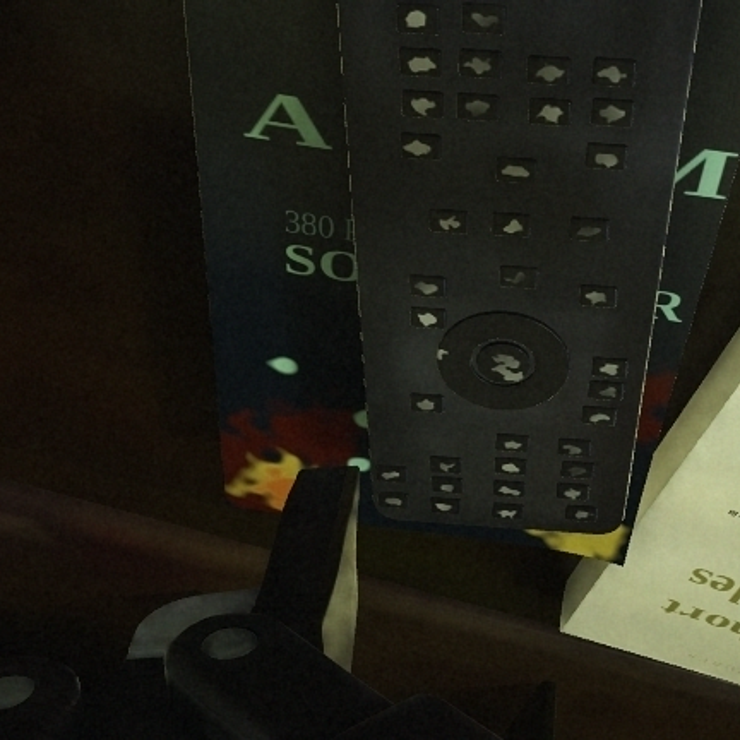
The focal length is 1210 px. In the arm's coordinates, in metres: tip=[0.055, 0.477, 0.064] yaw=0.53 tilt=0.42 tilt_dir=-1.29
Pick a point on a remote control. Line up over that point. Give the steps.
Remote control: at (523, 108)
Where the gripper would land: (660, 213)
Offset right in the picture ≈ -0.026 m
Offset up in the picture ≈ 0.020 m
Picture right, in the arm's axes = (cos(yaw), sin(yaw)) = (cos(0.53), sin(0.53)) = (0.863, 0.506)
Picture up, in the arm's axes = (-sin(yaw), cos(yaw)) = (-0.506, 0.863)
Move = offset right × picture right + offset up × picture up = -0.026 × (0.863, 0.506) + 0.020 × (-0.506, 0.863) = (-0.033, 0.004) m
Goal = tip + move = (0.055, 0.477) + (-0.033, 0.004) = (0.022, 0.481) m
Distance to move = √((-0.033)² + 0.004²) = 0.033 m
Lined up to begin with (within 0.02 m)? 0.033 ≥ 0.02, so no
